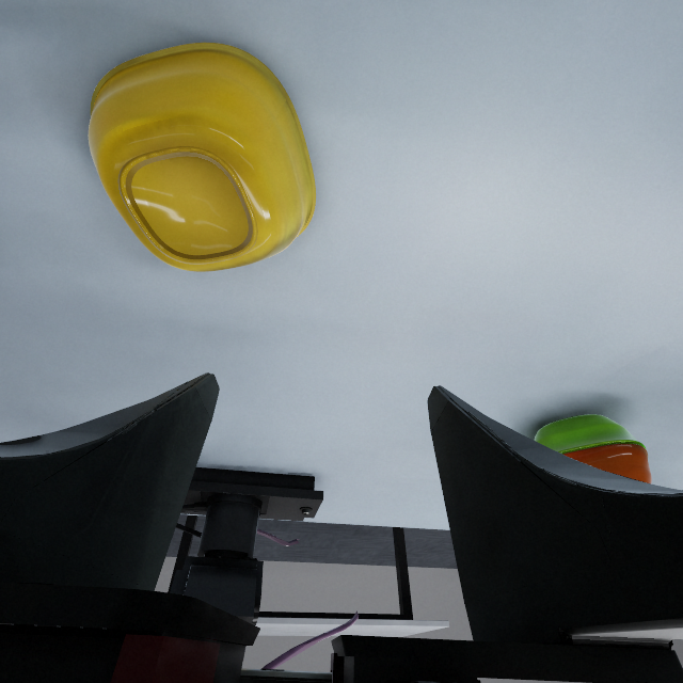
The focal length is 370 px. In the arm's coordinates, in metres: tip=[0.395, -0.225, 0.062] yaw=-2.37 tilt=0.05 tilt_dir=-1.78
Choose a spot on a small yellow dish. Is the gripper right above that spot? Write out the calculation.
Small yellow dish: pixel (196, 197)
Where the gripper would land: (328, 233)
Error right in the picture ≈ -0.054 m
Error up in the picture ≈ 0.039 m
Picture right, in the arm's axes = (cos(yaw), sin(yaw)) = (cos(-2.37), sin(-2.37)) = (-0.717, -0.697)
Picture up, in the arm's axes = (-sin(yaw), cos(yaw)) = (0.697, -0.717)
Move = error right × picture right + error up × picture up = -0.054 × (-0.717, -0.697) + 0.039 × (0.697, -0.717) = (0.066, 0.010) m
New position = tip + move = (0.395, -0.225) + (0.066, 0.010) = (0.461, -0.215) m
Length of the move = √(0.066² + 0.010²) = 0.067 m
Lined up (within 0.02 m)? 0.067 ≥ 0.02, so no
